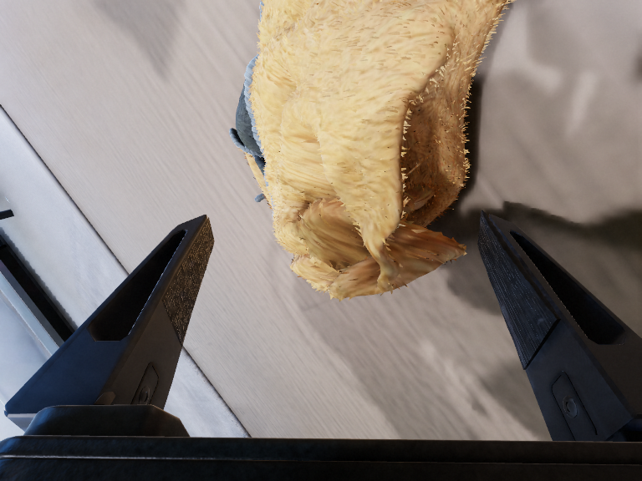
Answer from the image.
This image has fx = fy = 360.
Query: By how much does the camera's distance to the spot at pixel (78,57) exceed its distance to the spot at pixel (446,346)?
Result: ~5 inches
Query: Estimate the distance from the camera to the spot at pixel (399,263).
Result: ~5 inches
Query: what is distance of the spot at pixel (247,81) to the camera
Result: ~7 inches
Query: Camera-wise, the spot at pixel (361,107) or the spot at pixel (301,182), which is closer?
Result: the spot at pixel (361,107)
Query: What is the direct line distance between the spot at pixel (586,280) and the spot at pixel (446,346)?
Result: ~3 inches
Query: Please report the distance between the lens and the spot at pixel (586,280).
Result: ~5 inches
